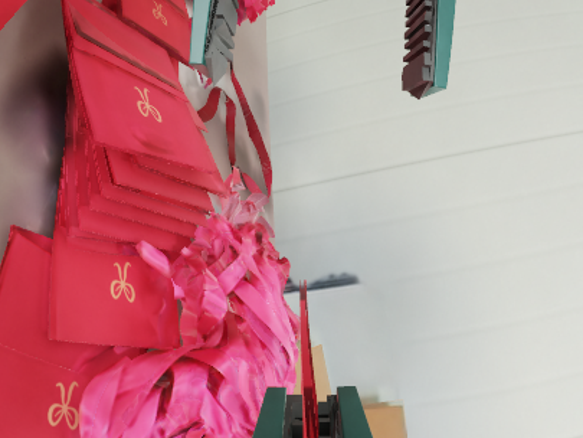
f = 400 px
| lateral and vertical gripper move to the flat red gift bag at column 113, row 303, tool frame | 14 cm left, then 4 cm down |
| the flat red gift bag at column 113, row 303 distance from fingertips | 23 cm |
